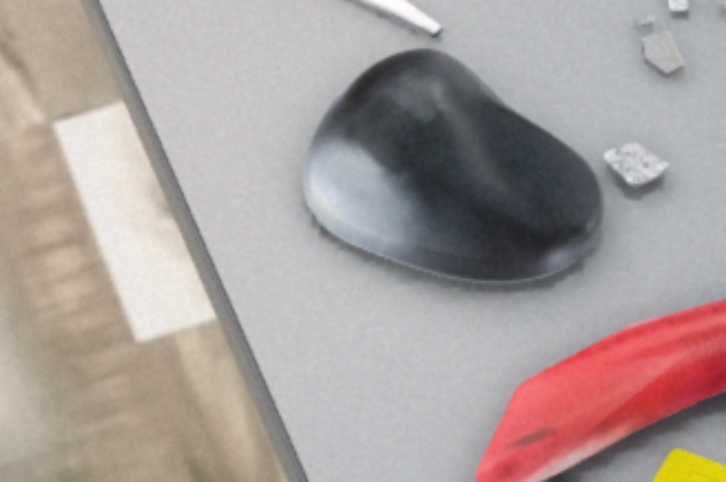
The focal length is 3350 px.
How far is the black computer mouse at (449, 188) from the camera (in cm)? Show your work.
Real size ≈ 9.9 cm
Opposite edges: (334, 98), (556, 271)
Apparent size = √((556 − 334)² + (271 − 98)²) = 281 px
Depth = focal length × real size / apparent size = 3350 × 9.9 / 281 = 118.0 cm
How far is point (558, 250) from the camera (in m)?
1.143
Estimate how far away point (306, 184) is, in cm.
117.1
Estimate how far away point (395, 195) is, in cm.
114.6
